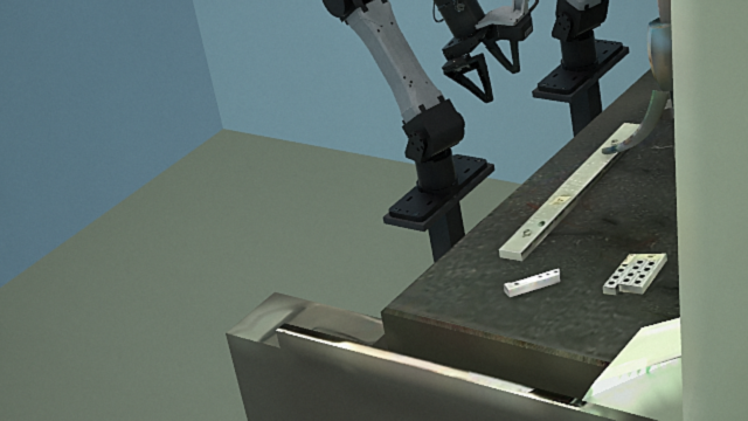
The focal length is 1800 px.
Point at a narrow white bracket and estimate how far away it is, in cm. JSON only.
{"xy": [545, 278], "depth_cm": 263.8}
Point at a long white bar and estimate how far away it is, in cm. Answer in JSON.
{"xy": [528, 243], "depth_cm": 273.2}
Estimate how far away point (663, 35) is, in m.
2.780
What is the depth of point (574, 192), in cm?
284.5
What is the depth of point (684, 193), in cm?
205.3
